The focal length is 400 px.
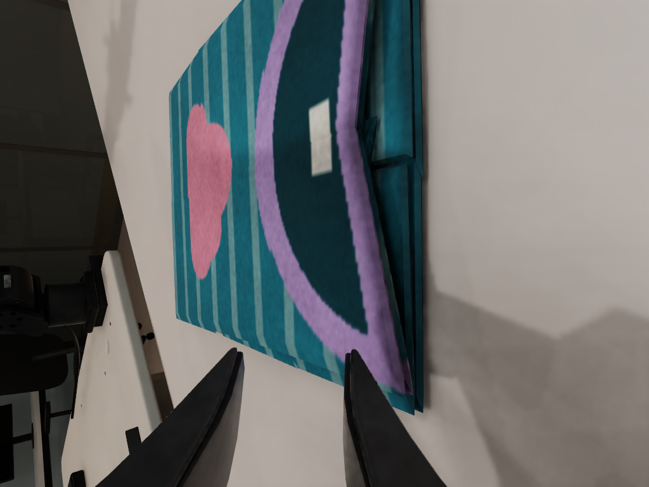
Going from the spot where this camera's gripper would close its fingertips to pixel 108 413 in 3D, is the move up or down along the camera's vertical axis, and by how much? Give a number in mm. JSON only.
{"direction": "down", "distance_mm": 217}

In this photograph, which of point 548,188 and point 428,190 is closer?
point 548,188

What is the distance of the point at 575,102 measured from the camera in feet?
0.339

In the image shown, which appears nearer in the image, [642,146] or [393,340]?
[642,146]

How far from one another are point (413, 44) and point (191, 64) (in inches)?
6.69

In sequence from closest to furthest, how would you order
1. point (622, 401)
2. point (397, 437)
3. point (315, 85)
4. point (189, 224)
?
point (397, 437) < point (622, 401) < point (315, 85) < point (189, 224)

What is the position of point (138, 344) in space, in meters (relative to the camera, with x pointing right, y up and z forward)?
(-0.230, -0.124, 0.499)

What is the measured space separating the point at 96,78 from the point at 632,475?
0.748 m

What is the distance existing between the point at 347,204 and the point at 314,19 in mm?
73

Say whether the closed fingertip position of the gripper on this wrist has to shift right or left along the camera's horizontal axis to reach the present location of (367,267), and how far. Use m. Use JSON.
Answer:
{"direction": "right", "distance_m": 0.021}

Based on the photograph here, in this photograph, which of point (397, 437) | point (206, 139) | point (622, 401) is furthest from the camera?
point (206, 139)

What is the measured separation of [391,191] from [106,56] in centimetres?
59.0

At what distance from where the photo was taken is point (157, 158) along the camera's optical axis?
1.267ft

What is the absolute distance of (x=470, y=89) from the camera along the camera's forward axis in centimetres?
12.6

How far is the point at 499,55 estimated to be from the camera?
0.389 ft

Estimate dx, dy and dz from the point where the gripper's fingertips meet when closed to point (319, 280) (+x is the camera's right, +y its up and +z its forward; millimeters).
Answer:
(5, 18, 45)

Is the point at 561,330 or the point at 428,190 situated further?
the point at 428,190

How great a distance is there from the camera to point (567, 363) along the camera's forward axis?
0.348 feet

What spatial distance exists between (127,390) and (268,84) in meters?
0.470

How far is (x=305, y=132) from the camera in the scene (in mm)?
157

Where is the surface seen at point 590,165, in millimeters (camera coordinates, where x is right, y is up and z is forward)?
(67, 20, 101)

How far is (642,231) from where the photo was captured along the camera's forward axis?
9.3cm

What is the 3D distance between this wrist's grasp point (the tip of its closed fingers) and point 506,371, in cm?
6.2

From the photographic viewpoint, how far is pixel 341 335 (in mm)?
144

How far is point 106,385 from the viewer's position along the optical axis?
0.596 metres

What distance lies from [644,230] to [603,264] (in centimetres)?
1.2

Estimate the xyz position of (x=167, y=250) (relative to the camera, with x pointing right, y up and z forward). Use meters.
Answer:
(-0.144, -0.006, 0.369)
